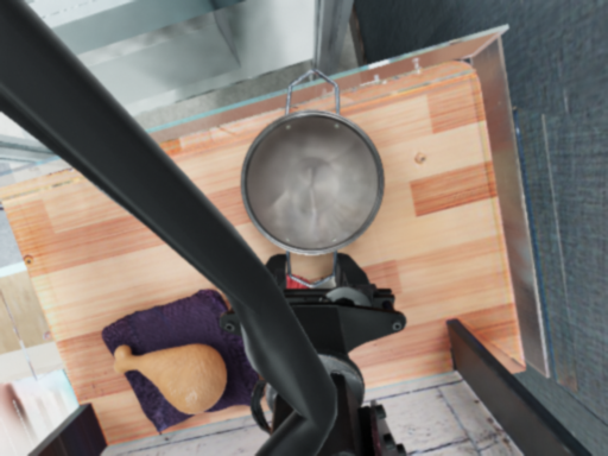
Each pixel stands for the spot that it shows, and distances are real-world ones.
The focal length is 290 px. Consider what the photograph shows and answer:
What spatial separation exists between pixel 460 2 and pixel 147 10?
31.9 cm

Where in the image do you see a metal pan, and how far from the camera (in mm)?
(299, 198), 230 mm

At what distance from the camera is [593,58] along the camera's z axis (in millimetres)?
197

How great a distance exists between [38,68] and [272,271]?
6.84 inches

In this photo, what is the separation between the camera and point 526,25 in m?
0.242

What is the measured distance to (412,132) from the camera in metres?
0.227

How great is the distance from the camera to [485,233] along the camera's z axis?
236 mm

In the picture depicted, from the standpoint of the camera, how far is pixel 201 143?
0.231 meters

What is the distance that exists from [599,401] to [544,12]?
34.2 centimetres

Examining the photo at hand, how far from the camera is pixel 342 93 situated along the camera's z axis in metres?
0.224

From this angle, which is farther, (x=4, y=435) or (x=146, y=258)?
(x=4, y=435)

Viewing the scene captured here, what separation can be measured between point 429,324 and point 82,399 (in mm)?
321

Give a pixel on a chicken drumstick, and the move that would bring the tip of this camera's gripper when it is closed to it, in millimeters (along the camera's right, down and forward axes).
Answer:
(201,369), offset (-83, 77, -3)

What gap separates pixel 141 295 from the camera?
24.8cm

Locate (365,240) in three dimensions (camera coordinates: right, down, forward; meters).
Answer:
(0.051, 0.010, 0.239)

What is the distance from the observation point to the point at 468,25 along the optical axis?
31.2 centimetres

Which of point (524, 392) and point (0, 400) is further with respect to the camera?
point (0, 400)

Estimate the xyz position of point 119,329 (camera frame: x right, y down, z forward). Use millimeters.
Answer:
(-155, 85, 240)
